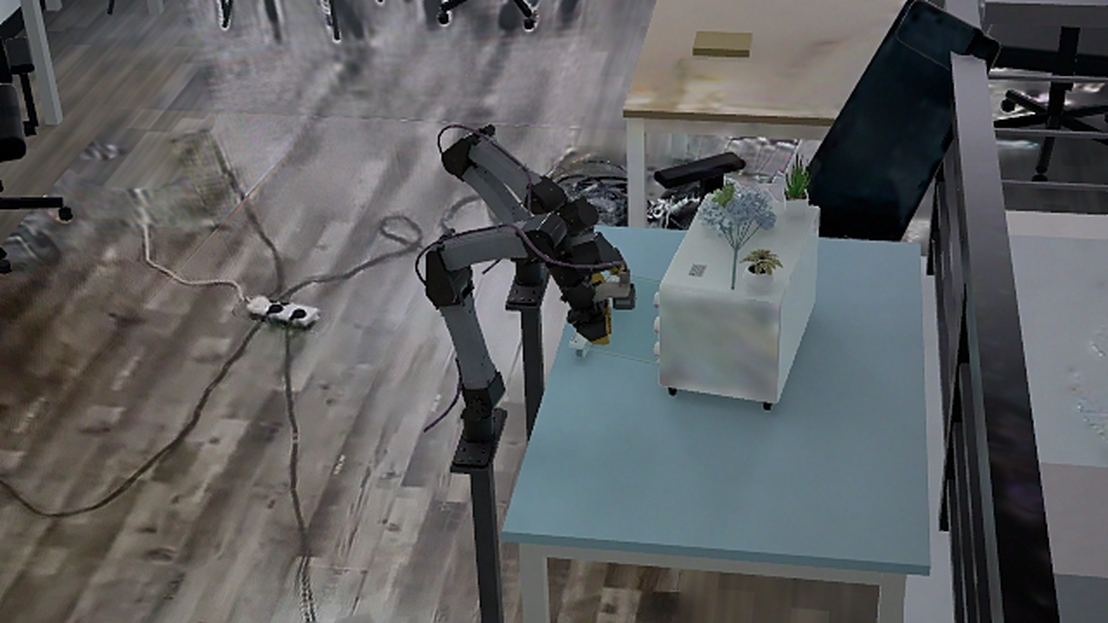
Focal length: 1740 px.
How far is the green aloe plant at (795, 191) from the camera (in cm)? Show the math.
Physical size: about 11.3 cm
Edge pixels: (794, 216), (798, 163)
Apparent size = sqrt((798 - 794)^2 + (216 - 163)^2) = 53 px
Distance = focal length * physical size / apparent size = 1740 * 11.3 / 53 = 371.0 cm
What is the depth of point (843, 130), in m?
4.817
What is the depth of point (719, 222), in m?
3.698
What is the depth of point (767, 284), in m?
3.515
